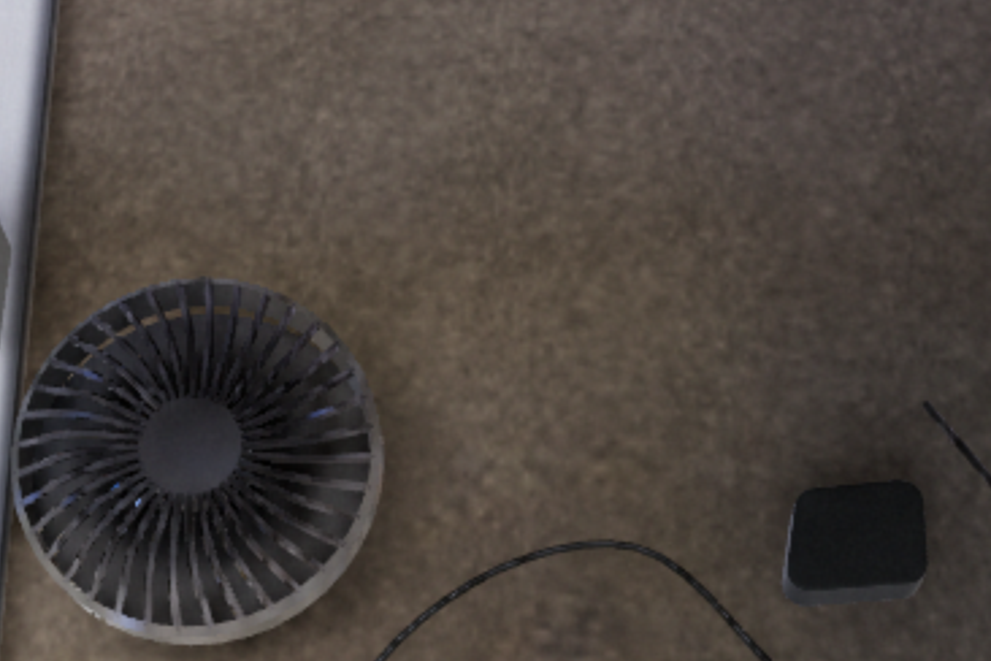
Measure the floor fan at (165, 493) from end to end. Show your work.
Real span ≈ 20.9 cm
Endpoints: (66, 593), (331, 328)
Apparent span = √((331 - 66)² + (593 - 328)²) = 375 px
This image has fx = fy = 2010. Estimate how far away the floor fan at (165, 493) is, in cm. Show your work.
Depth = focal length × real span / apparent span = 2010 × 20.9 / 375 = 112.0 cm
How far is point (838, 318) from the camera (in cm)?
119.4
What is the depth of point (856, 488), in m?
1.111
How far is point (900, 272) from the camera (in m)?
1.203
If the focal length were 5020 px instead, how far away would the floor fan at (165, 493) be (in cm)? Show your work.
Depth = focal length × real span / apparent span = 5020 × 20.9 / 375 = 279.8 cm
